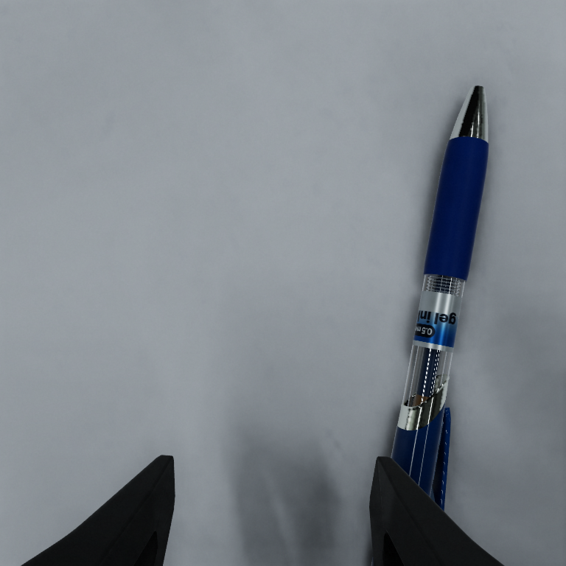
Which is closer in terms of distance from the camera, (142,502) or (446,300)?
(142,502)

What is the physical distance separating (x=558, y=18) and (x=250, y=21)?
91 millimetres

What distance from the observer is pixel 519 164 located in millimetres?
144

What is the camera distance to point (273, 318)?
0.141 m

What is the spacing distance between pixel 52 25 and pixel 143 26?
0.027 m

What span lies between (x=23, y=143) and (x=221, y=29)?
6.6cm

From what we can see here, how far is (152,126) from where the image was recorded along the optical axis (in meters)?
0.144

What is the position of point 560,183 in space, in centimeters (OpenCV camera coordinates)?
(8.0, -2.9, 14.4)

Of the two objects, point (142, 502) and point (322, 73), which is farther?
point (322, 73)

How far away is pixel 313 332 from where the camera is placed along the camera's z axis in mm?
140

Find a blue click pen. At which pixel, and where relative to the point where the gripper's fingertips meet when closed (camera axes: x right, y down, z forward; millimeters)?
(427, 366), offset (40, -21, 21)

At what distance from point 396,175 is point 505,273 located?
4.2cm

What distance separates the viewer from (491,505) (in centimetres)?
13.7

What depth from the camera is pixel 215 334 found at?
14.0 cm

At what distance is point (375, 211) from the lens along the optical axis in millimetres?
143

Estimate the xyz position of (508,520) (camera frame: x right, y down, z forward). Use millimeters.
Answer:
(62, 66, 137)

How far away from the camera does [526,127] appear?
145 mm
